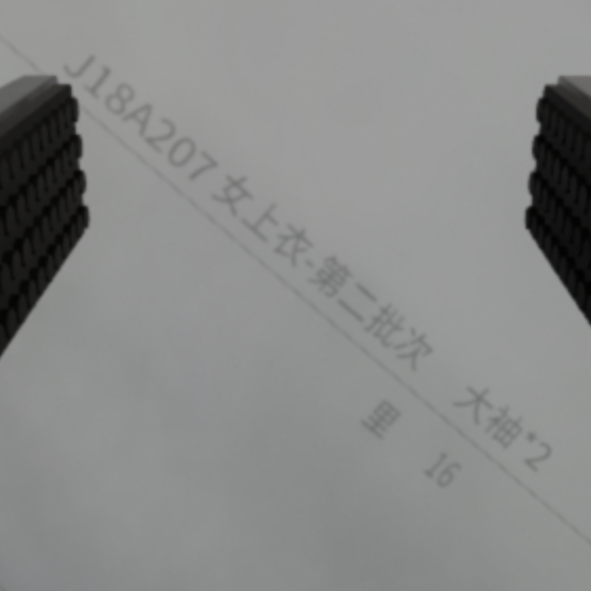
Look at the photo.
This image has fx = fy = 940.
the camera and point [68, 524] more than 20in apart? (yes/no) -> no
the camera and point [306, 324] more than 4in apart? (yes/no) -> yes
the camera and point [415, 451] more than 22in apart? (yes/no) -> no
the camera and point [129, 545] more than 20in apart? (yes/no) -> no
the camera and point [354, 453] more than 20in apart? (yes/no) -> no
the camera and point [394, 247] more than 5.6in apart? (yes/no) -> yes
